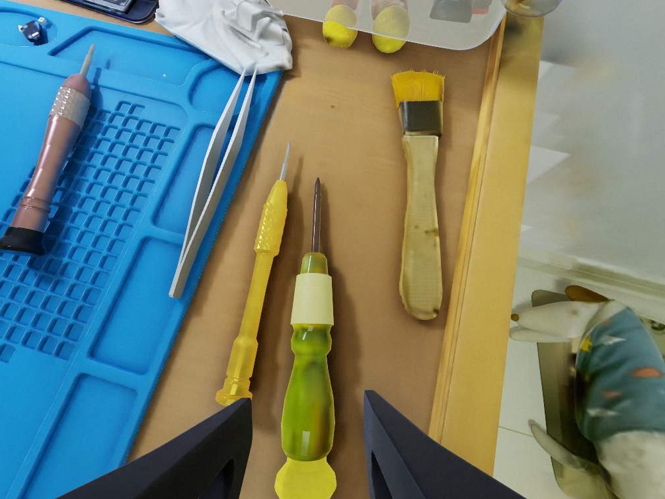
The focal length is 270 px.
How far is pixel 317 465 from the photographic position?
87 mm

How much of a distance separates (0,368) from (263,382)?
0.349 feet

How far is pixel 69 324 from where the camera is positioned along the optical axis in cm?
11.2

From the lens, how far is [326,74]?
14.6 centimetres

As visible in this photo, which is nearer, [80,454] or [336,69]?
[80,454]

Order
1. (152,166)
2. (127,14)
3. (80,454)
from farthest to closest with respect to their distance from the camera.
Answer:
(127,14), (152,166), (80,454)

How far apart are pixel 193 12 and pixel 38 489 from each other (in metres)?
0.227

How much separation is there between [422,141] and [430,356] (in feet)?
0.324

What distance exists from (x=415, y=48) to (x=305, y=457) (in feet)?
0.654

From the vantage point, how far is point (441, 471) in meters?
0.036

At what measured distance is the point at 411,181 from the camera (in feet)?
0.405

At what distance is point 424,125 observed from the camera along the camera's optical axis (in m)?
0.128

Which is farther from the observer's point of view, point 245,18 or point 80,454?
point 245,18

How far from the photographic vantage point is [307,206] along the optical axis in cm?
12.7

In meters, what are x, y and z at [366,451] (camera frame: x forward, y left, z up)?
(0.071, -0.009, -0.054)

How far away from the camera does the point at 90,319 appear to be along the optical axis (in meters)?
0.112

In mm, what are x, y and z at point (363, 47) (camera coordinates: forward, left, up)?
(150, -18, 114)
